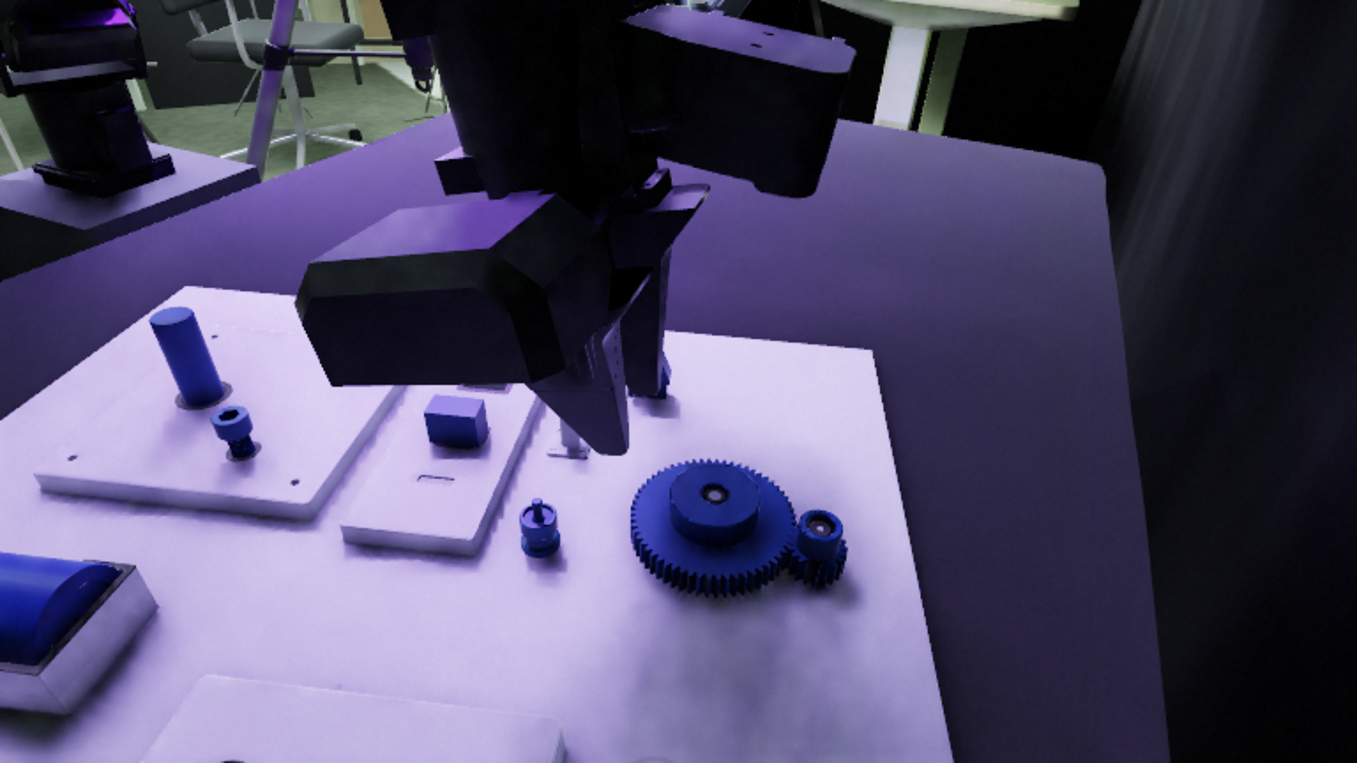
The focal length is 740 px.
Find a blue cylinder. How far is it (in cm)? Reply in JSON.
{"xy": [179, 339], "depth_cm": 30.0}
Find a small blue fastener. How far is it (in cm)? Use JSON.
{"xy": [234, 428], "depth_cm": 28.3}
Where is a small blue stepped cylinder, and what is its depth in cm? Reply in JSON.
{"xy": [539, 544], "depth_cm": 26.8}
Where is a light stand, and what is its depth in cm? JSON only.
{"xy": [264, 108], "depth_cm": 90.8}
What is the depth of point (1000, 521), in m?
0.304
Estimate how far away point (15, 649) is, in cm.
20.6
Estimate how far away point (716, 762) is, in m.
0.212
